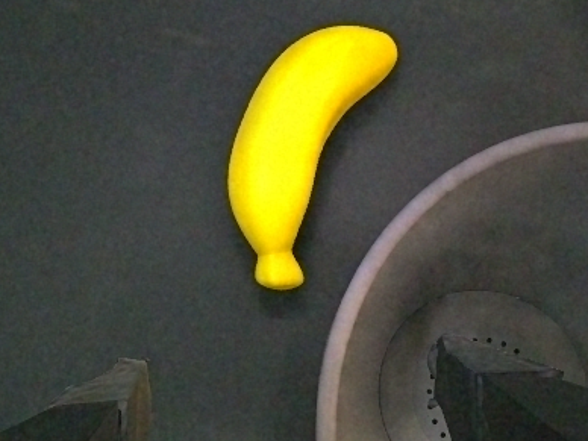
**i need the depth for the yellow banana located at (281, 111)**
9.0 inches

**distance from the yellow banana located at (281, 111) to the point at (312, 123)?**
0.4 inches

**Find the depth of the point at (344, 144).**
10.3 inches

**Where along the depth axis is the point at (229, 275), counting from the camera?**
9.9 inches

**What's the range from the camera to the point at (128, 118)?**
10.3 inches

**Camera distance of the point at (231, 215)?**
10.1 inches

